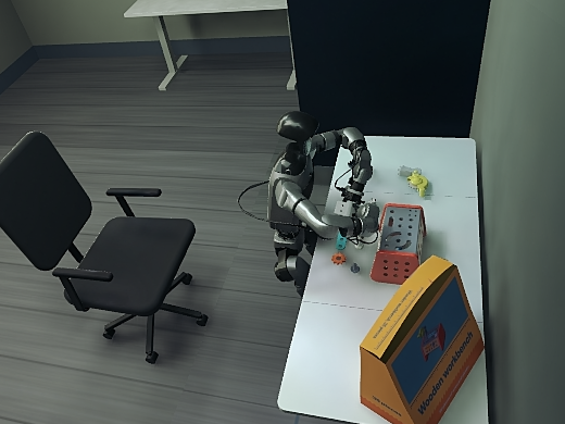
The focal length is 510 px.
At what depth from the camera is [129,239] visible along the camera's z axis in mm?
2497

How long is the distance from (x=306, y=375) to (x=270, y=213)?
59.2cm

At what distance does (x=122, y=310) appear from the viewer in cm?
221.0

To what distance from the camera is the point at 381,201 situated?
213.8 cm

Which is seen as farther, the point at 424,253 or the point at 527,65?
the point at 424,253

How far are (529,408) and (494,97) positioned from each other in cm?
127.6

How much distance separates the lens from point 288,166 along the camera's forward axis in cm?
177.0

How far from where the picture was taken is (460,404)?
148.4 cm

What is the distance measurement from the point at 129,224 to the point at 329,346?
4.463 feet

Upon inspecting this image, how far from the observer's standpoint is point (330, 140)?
1.931 metres

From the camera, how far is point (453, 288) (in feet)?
4.818

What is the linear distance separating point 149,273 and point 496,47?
1749 millimetres

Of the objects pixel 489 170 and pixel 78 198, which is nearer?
pixel 489 170

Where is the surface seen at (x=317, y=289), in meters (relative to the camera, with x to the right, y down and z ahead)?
(0.127, 0.282, 1.847)

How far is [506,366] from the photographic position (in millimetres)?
1356

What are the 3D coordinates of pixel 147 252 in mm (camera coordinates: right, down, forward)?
(-653, 197, 2415)

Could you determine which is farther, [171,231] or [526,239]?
[171,231]
